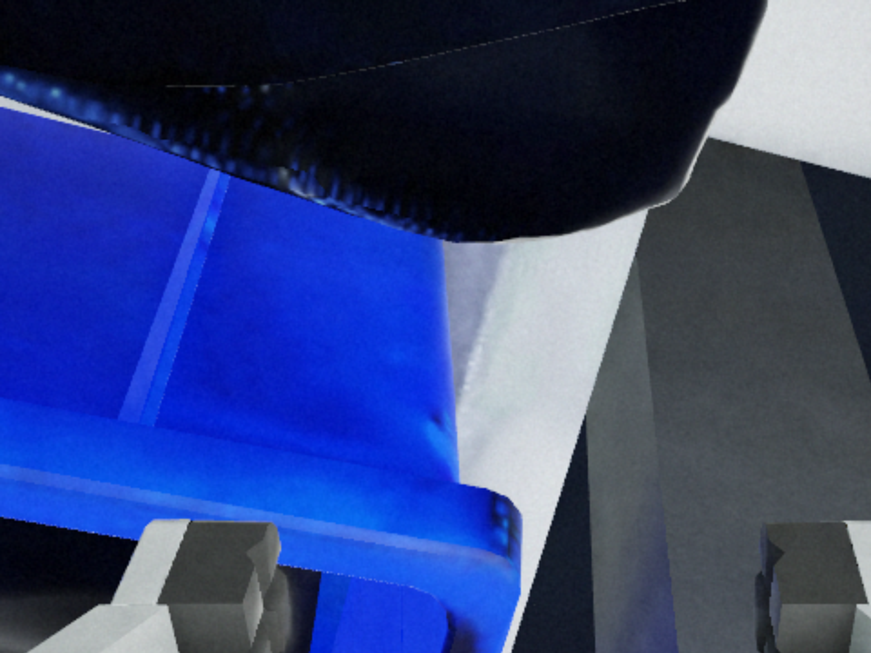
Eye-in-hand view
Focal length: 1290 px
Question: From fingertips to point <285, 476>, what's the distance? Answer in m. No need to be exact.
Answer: 0.15 m

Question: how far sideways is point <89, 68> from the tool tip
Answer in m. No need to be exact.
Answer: left: 0.13 m

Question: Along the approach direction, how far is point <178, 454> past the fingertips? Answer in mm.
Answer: 113 mm

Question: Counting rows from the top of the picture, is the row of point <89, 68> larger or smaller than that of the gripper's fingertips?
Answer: smaller

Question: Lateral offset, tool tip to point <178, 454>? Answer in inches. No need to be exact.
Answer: left: 3 in

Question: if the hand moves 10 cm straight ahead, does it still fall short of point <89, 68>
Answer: yes

